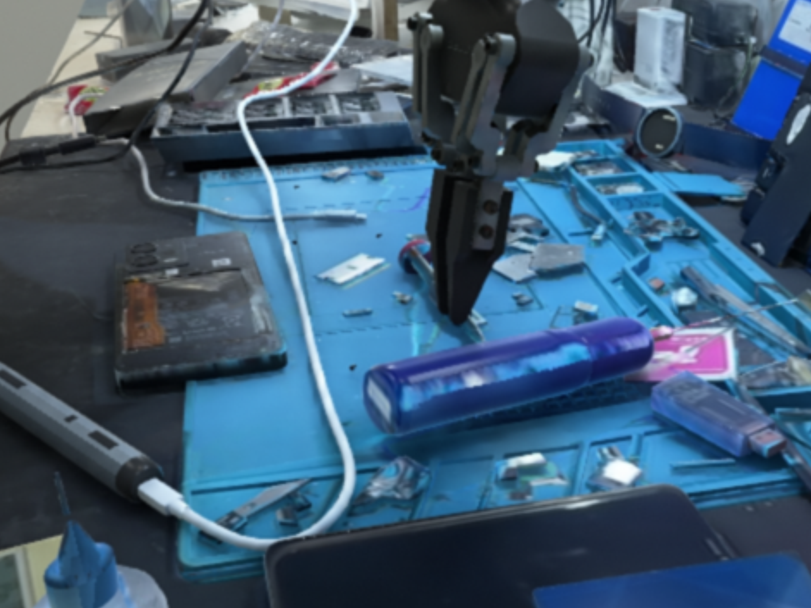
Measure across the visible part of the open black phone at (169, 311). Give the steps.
True size ≈ 7.6 cm
Edges: (113, 319), (268, 298)
Size in pixels = sqrt((268 - 113)^2 + (319 - 298)^2) = 156 px
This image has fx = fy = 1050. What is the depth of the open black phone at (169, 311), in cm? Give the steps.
Depth = focal length * true size / size in pixels = 1050 * 7.6 / 156 = 51.2 cm
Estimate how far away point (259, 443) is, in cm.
43.2
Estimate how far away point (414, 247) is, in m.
0.573
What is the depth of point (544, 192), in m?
0.706
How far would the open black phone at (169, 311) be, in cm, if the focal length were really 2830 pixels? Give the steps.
Depth = focal length * true size / size in pixels = 2830 * 7.6 / 156 = 137.9 cm
